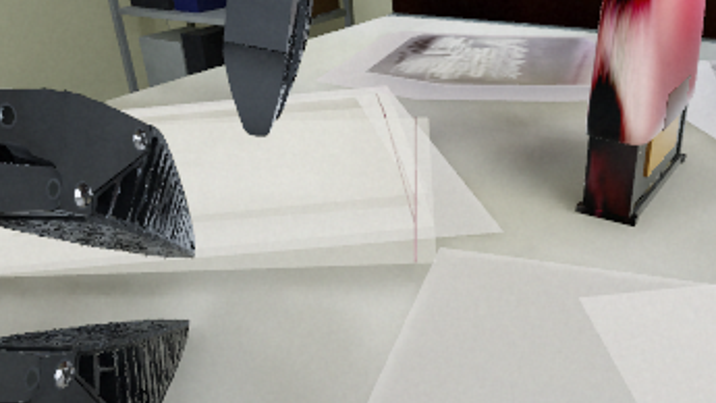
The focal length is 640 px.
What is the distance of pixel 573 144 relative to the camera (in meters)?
0.31

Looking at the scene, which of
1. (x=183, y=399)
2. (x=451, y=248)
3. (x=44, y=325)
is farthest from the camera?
(x=451, y=248)

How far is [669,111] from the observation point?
23.2cm

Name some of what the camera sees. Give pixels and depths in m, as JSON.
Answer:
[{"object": "flat bag", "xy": [368, 115], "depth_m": 0.348}]

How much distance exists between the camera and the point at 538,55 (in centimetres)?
45.5

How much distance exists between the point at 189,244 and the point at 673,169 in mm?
206

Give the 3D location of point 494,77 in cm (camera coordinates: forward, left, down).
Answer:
(40.9, -9.0, -8.1)

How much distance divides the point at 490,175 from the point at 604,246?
0.07m

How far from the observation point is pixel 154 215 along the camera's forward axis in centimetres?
16.1

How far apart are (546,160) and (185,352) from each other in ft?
0.61

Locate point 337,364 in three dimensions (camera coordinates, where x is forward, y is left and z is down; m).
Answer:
(0.180, 0.005, 0.045)

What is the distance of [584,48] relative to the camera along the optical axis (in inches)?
18.35

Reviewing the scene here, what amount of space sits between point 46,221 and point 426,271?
0.12 meters

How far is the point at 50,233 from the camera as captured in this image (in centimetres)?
15.7

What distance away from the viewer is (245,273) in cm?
22.7

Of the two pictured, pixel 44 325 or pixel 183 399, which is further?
pixel 44 325

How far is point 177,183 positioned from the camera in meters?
0.18
